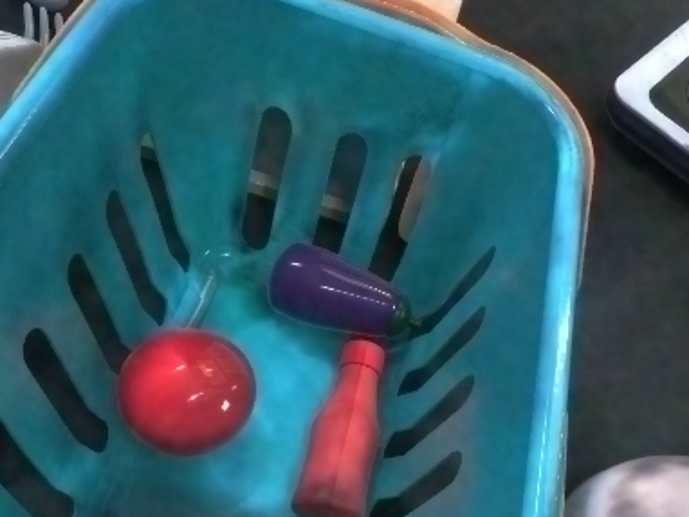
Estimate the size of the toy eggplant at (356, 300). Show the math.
Physical size: about 7.3 cm
Edge pixels: (270, 271), (421, 322)
Apparent size = sqrt((421 - 270)^2 + (322 - 271)^2) = 159 px
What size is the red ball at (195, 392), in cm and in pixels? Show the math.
Physical size: about 5.2 cm
Edge pixels: (117, 392), (256, 392)
Apparent size = 256 - 117 = 139 px
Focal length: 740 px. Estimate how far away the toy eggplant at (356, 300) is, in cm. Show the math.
Distance = focal length * physical size / apparent size = 740 * 7.3 / 159 = 34.0 cm
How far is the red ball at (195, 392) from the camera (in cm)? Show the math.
Distance = focal length * physical size / apparent size = 740 * 5.2 / 139 = 27.7 cm
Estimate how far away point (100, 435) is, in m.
0.308
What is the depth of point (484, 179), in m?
0.313
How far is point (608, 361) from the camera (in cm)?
39.8
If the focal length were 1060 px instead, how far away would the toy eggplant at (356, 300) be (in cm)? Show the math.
Distance = focal length * physical size / apparent size = 1060 * 7.3 / 159 = 48.7 cm
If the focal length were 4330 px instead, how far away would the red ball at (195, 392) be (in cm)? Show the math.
Distance = focal length * physical size / apparent size = 4330 * 5.2 / 139 = 162.0 cm
